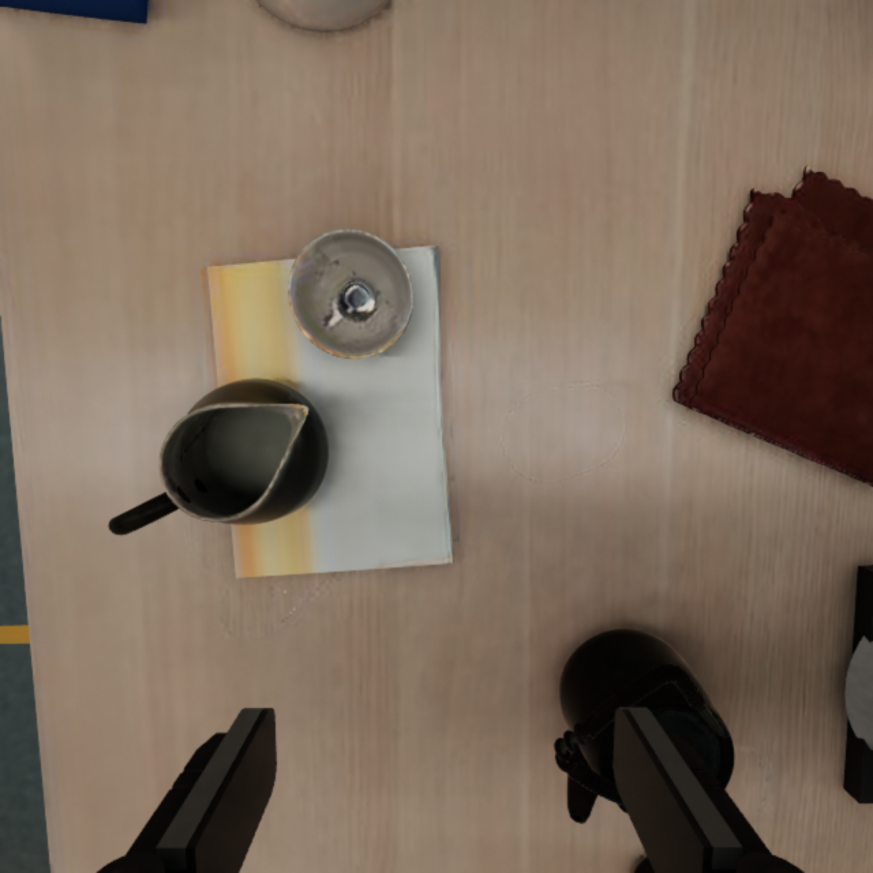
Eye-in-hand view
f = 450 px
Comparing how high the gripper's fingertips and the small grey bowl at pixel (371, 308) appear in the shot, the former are lower.
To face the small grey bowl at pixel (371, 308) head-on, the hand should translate 4.3cm left and 14.1cm up.
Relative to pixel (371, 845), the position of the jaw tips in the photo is higher.
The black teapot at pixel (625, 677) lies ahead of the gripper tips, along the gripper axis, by 14.7cm.
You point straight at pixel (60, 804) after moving 27.9cm left and 21.4cm down.
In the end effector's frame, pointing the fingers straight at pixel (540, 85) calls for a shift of 6.4cm right and 28.2cm up.
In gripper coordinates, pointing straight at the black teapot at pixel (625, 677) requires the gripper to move down.
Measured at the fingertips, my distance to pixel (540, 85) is 34.8cm.
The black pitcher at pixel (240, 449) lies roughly 23.3cm from the fingertips.
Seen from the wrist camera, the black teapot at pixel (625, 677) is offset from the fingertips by 11.2cm right.
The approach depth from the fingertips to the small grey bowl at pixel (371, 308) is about 18.2cm.
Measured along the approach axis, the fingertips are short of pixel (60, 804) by 19.5cm.
